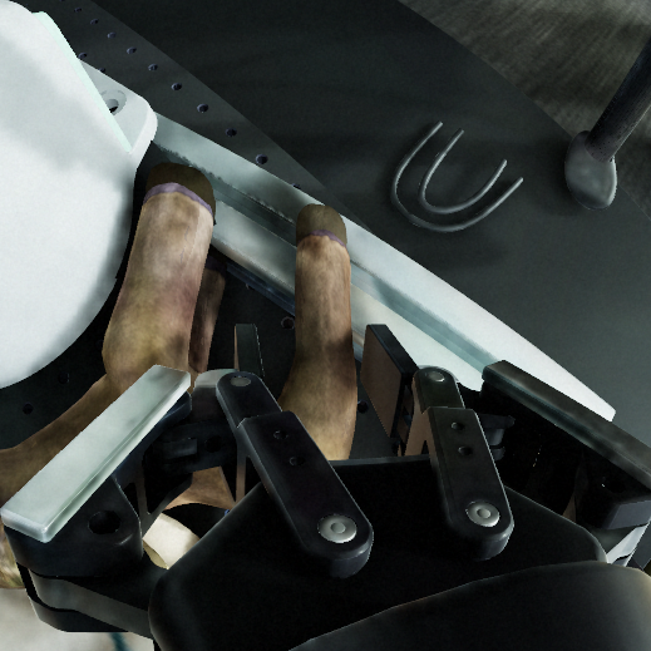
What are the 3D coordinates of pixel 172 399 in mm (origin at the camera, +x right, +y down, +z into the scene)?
(-34, 17, 110)

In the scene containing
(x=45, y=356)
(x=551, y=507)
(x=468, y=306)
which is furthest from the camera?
(x=468, y=306)

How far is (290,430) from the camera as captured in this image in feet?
0.33

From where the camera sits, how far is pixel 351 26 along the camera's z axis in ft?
1.01

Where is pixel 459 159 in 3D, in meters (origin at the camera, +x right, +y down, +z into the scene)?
(0.081, -0.094, 0.281)

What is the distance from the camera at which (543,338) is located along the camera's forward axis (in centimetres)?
25.6

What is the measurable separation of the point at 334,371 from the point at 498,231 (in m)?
0.15

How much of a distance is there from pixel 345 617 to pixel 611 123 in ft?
0.94

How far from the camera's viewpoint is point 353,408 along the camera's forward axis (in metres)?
0.17

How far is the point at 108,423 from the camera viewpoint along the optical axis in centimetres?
9.5

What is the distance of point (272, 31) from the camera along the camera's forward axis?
303mm

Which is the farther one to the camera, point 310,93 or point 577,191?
point 310,93

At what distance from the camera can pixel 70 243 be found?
0.506 ft

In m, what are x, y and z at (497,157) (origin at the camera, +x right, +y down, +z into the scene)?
(0.106, -0.098, 0.284)

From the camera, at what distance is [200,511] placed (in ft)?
0.69

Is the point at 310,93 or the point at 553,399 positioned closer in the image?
the point at 553,399

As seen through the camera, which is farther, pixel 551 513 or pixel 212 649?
pixel 551 513

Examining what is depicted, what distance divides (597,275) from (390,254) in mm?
147

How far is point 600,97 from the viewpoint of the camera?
126.3 centimetres

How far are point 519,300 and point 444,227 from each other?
5.6 cm

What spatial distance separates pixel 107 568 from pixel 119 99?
197 millimetres

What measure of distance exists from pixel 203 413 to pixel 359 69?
0.854ft

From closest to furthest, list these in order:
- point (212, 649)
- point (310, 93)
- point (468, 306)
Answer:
point (212, 649), point (468, 306), point (310, 93)
